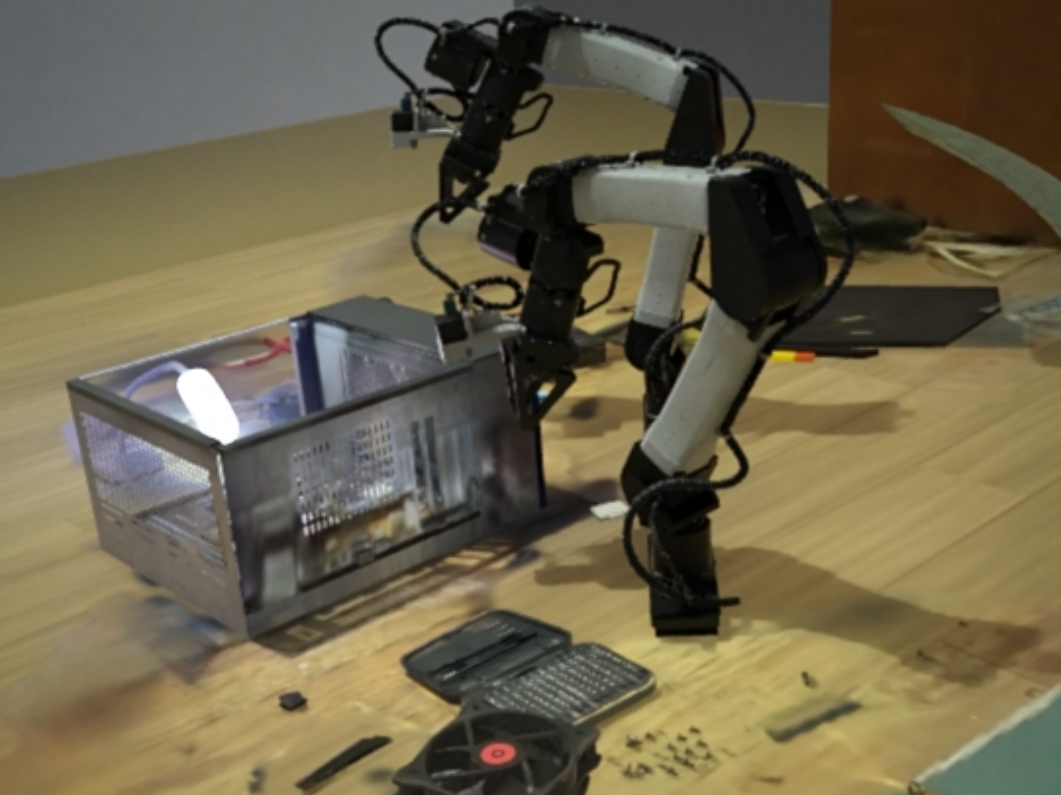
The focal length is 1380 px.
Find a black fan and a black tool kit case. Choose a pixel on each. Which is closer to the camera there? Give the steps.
Black fan: at (503, 748), depth ≈ 105.9 cm
Black tool kit case: at (599, 684), depth ≈ 126.1 cm
Depths: 105.9 < 126.1
Closer: black fan
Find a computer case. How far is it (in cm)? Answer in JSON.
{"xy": [397, 423], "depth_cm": 147.9}
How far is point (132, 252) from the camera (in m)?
3.114
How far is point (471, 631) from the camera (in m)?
1.382
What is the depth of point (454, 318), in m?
1.404
